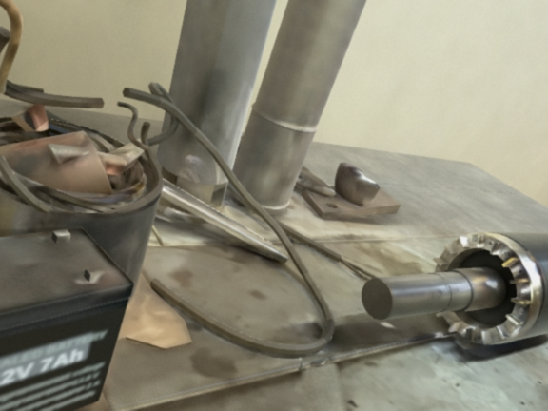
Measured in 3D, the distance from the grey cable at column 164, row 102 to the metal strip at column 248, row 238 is 18.8 cm.
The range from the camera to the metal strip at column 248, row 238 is 54.9 cm.
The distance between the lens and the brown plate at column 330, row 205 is 75.6 cm.
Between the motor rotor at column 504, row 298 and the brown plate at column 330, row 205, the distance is 29.5 cm.
